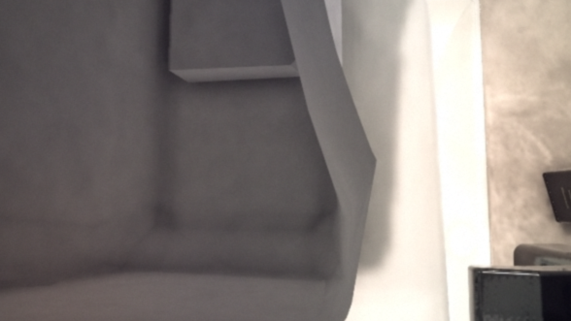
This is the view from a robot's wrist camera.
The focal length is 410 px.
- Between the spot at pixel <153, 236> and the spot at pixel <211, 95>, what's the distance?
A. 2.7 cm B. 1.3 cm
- A
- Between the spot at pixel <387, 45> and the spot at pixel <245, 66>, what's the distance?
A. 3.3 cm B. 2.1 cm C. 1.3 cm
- A
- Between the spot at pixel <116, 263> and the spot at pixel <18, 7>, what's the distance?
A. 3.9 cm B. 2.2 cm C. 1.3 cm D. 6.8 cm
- A
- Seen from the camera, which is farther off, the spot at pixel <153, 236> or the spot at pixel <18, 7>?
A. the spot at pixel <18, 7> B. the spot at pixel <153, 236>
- B
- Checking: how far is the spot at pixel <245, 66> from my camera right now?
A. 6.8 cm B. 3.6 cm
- A
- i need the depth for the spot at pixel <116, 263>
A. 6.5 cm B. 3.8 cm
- A
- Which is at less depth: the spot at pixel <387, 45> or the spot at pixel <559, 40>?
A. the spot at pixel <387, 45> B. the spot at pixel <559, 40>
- A
